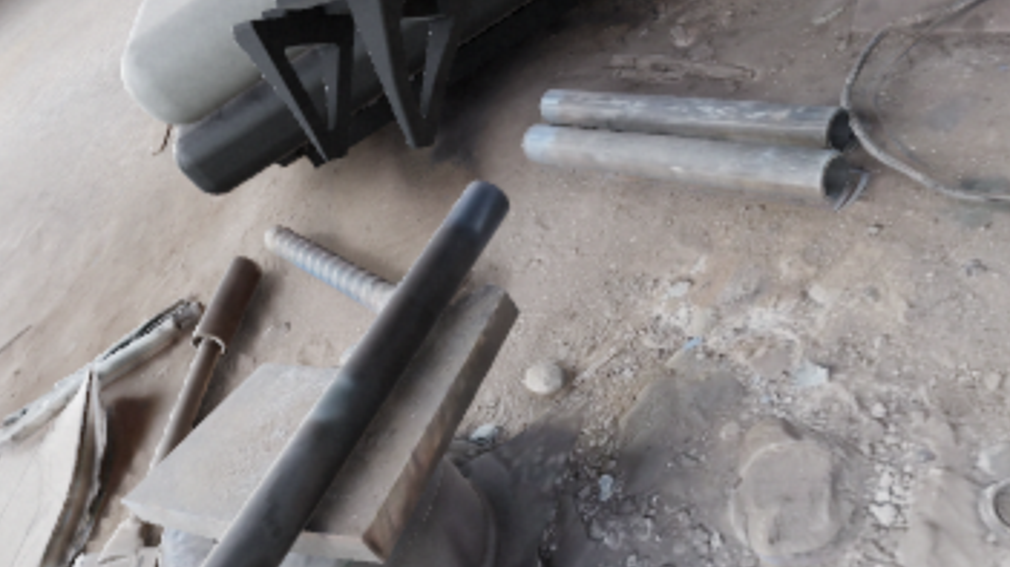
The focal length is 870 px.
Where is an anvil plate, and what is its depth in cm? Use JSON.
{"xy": [346, 513], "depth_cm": 38.2}
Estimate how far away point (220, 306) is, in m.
0.765
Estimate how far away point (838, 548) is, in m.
0.394
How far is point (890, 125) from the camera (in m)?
0.534
